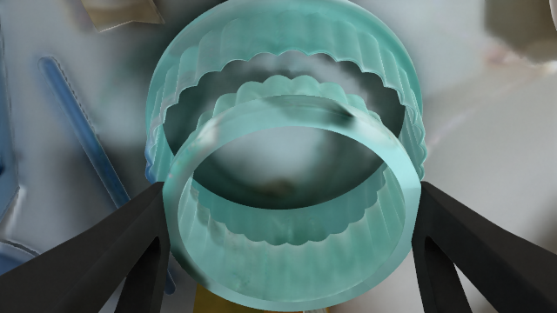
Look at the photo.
Input: If I wanted my jaws lined up with the large teal scalloped ring cutter at (231,41), how far would I slide sideways in cm?
Output: 1.6 to the left
Input: What's the remaining forward stroke to the large teal scalloped ring cutter at (231,41) in cm? Leave out the unit.
Output: 2.2
